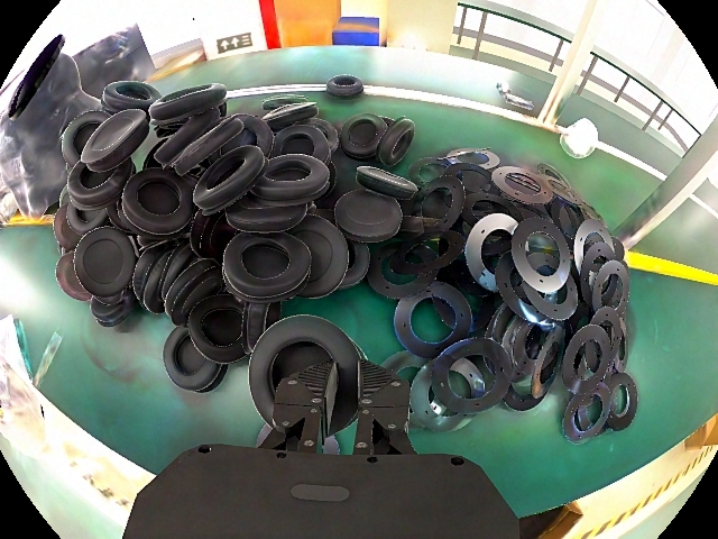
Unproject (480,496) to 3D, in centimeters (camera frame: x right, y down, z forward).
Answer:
(2.7, 5.0, 4.2)

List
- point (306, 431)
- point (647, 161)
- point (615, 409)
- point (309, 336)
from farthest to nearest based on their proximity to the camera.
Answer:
point (647, 161), point (615, 409), point (309, 336), point (306, 431)

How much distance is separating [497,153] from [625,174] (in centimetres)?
50.2

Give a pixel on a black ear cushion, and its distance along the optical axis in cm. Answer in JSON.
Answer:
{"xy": [230, 172], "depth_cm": 29.3}

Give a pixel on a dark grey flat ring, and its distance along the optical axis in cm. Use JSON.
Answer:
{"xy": [588, 292], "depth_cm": 28.6}

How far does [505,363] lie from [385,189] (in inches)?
10.59

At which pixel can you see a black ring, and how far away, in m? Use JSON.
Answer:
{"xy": [396, 134], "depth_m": 0.389}

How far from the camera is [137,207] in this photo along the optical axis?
0.727 feet

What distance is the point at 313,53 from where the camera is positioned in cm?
73.4

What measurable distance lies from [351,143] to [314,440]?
464 millimetres

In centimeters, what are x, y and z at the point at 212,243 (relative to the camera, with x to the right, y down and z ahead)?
(-18.0, -3.2, 30.7)

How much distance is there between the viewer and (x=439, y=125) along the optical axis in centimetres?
52.8

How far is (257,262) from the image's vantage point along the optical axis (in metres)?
0.287

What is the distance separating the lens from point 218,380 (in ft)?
0.989

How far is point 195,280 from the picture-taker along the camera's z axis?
0.276 metres

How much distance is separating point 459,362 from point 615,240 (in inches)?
14.24

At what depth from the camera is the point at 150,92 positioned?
25.8cm

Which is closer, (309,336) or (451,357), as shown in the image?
(309,336)

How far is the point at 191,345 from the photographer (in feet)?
1.040

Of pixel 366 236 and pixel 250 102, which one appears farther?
pixel 250 102
